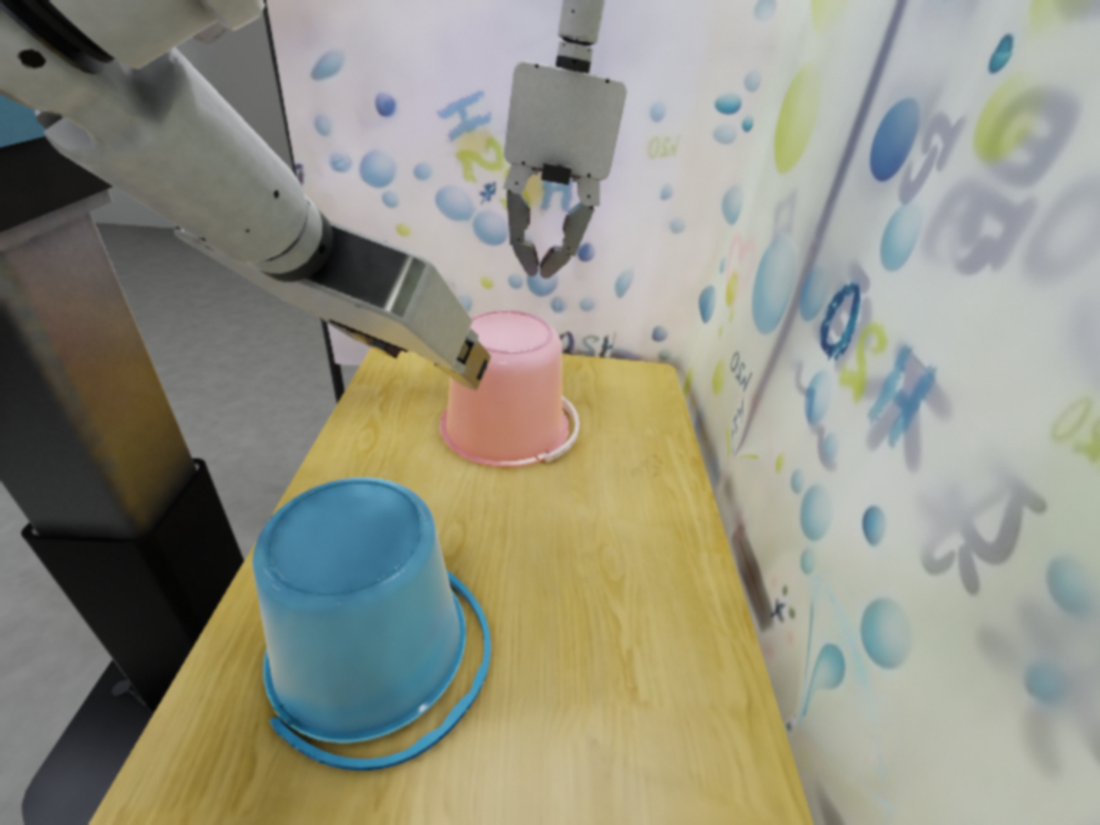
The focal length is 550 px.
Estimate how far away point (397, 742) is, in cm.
50.6
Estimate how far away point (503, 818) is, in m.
0.465
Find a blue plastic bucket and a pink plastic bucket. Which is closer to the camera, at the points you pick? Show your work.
Blue plastic bucket: pixel (367, 595), depth ≈ 43.5 cm
Pink plastic bucket: pixel (494, 430), depth ≈ 79.7 cm
Depths: 43.5 < 79.7
Closer: blue plastic bucket
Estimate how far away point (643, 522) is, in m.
0.753
